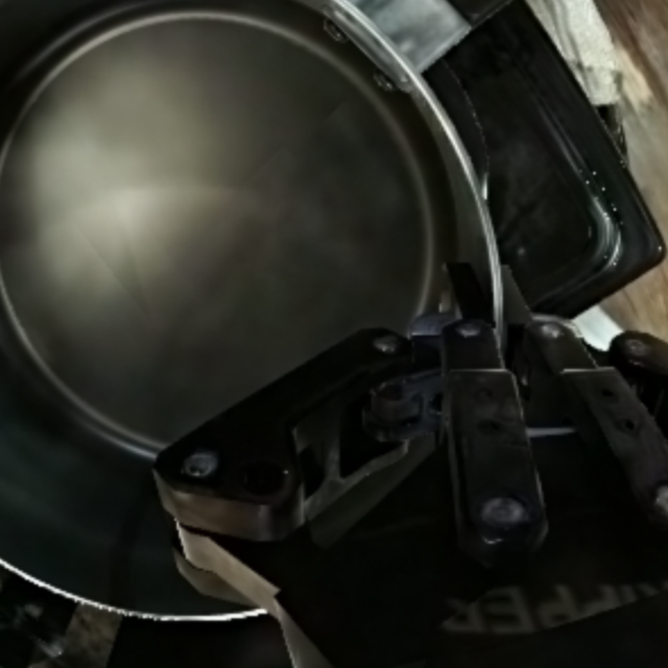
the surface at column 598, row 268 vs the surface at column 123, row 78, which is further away The surface at column 598, row 268
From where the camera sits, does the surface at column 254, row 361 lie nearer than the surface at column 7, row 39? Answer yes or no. No
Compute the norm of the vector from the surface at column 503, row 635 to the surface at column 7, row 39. 22 cm
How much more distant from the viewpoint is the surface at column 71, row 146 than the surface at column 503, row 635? 15 cm
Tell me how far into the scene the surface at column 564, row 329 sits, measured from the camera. 13 cm
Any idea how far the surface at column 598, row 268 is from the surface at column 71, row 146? 30 cm
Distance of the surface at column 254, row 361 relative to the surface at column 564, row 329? 14 cm
